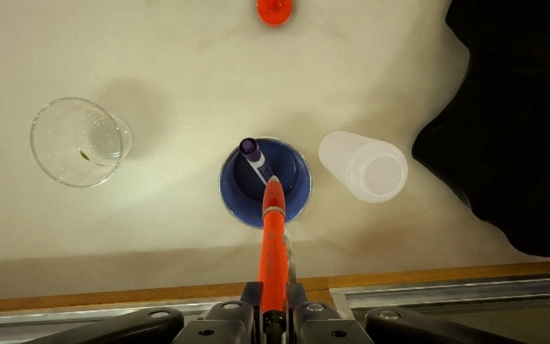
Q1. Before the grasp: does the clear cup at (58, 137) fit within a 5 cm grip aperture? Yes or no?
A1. No

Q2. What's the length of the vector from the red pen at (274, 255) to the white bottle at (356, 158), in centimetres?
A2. 14.5 cm

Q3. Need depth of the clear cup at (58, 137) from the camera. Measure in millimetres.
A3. 363 mm

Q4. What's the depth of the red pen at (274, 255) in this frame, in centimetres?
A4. 14.3 cm

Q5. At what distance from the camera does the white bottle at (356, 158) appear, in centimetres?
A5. 26.2 cm

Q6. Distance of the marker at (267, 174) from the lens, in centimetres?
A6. 36.4 cm

